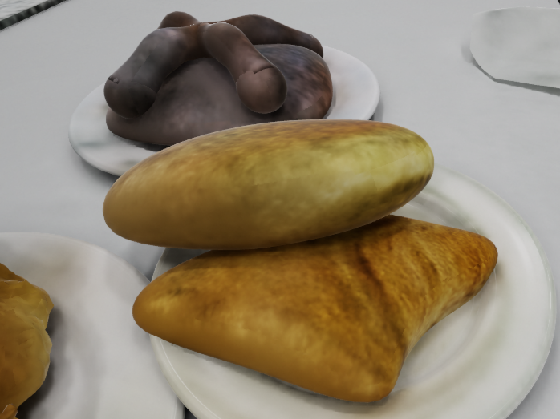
Which of the two, pixel x=464, y=393 or the white napkin @ x=501, y=45, is further from the camera? The white napkin @ x=501, y=45.
Which of the two, pixel x=328, y=185 or pixel x=351, y=110, is further from the camera? Pixel x=351, y=110.
Which of the two, pixel x=529, y=384 or pixel x=171, y=41, is further from the camera? Pixel x=171, y=41.
Which of the two, pixel x=452, y=230 or pixel x=201, y=391, is further from the camera? Pixel x=452, y=230.
